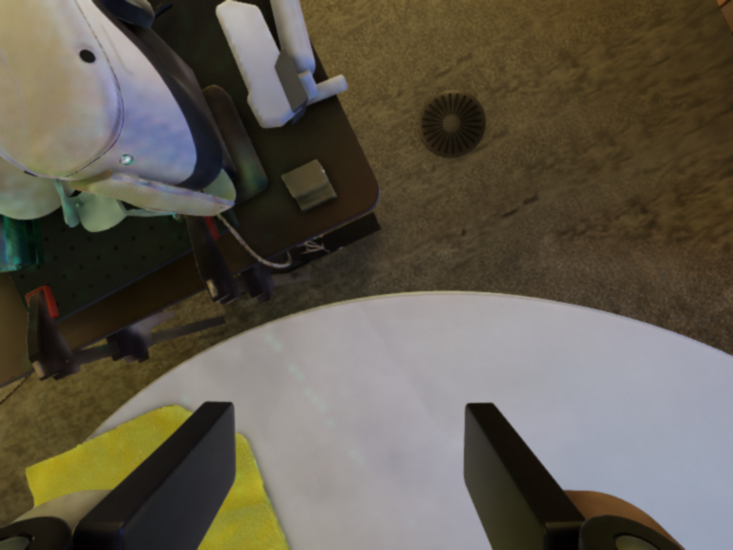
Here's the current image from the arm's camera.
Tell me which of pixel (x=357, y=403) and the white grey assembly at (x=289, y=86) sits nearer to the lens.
The white grey assembly at (x=289, y=86).
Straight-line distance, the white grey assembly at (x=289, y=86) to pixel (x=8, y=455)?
Approximately 1893 millimeters.
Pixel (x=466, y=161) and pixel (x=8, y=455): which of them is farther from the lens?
Pixel (x=8, y=455) is farther.
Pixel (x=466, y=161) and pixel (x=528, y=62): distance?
Roughly 370 millimeters in a straight line.
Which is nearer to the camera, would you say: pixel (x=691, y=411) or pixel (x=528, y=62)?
pixel (x=691, y=411)
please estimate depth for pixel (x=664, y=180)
1003 millimeters, roughly.
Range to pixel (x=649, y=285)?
The camera is 1017 millimeters from pixel (x=649, y=285).
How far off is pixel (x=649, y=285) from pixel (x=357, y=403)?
Around 1126 millimeters, point to point.
